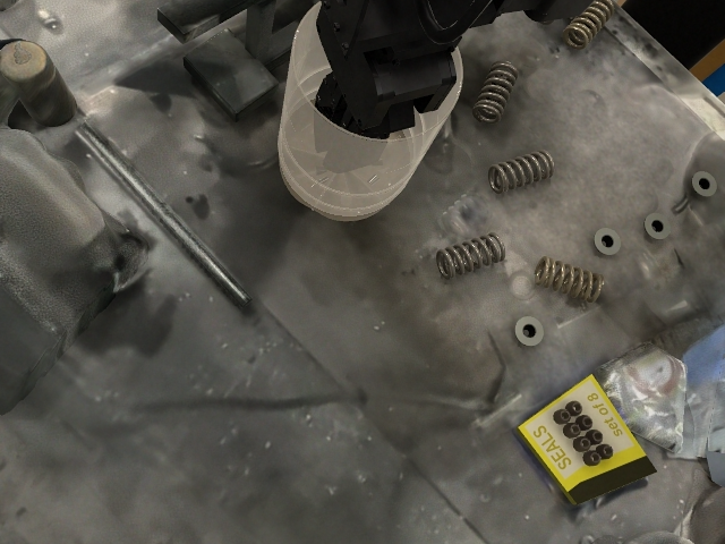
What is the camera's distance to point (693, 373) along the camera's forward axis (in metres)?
0.625

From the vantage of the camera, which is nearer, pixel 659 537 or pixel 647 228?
pixel 659 537

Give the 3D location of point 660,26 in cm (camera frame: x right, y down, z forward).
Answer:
(45.8, -37.6, 112.1)

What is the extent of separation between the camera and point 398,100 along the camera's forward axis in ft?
1.407

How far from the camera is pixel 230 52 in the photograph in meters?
0.615

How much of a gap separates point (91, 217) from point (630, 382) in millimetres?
443

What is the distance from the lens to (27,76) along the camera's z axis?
20.69 inches

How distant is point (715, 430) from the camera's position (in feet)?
1.977

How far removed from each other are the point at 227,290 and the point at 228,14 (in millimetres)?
204

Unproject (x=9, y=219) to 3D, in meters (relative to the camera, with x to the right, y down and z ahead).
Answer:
(-0.257, -0.038, 0.533)

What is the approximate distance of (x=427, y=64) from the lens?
0.426 metres

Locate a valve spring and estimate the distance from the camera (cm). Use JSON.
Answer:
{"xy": [542, 175], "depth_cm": 64.8}

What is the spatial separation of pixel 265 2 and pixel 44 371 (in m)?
0.317

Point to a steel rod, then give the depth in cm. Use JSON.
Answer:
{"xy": [220, 269], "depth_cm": 57.0}

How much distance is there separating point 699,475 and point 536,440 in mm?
148

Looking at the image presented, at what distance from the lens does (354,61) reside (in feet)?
1.414

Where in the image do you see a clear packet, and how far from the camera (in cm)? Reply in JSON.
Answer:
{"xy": [646, 391], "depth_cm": 59.8}

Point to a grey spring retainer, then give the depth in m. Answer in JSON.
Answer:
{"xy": [655, 221], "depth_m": 0.657}

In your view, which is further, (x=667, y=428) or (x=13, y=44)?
(x=667, y=428)

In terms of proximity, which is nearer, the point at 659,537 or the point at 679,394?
the point at 659,537

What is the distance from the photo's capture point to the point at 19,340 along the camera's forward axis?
517 millimetres
